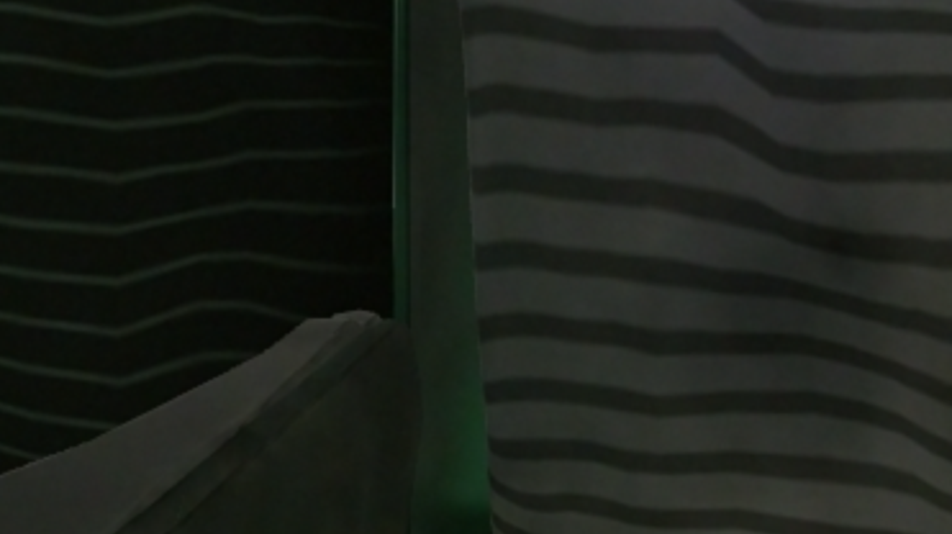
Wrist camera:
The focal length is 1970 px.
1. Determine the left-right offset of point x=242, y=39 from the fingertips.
4.2 cm to the left, more or less.
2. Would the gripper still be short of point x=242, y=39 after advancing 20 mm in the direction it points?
yes
